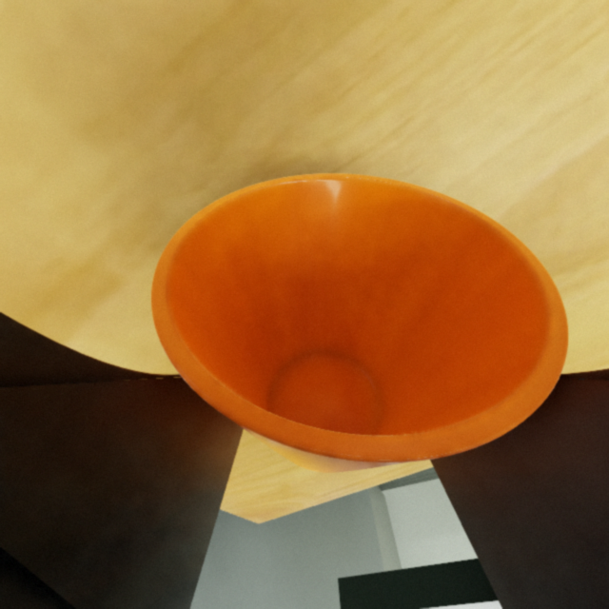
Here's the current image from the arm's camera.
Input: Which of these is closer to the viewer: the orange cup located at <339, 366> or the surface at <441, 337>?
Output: It looks like the surface at <441, 337> is nearer.
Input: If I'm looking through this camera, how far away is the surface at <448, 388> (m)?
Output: It's 0.065 metres away.
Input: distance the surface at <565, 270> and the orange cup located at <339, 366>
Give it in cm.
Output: It comes to 12.6 centimetres.
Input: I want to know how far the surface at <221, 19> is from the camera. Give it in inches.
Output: About 3.2 inches from the camera.
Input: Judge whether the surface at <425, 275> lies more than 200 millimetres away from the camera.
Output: no
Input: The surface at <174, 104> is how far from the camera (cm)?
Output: The surface at <174, 104> sits about 9.2 centimetres away.
